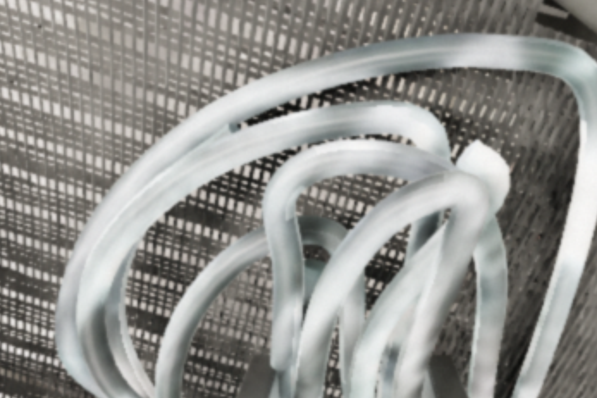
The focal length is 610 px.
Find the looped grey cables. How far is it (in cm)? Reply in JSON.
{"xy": [310, 328], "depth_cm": 12.5}
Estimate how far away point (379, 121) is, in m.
0.118
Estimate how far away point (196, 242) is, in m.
0.165
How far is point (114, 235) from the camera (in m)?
0.128
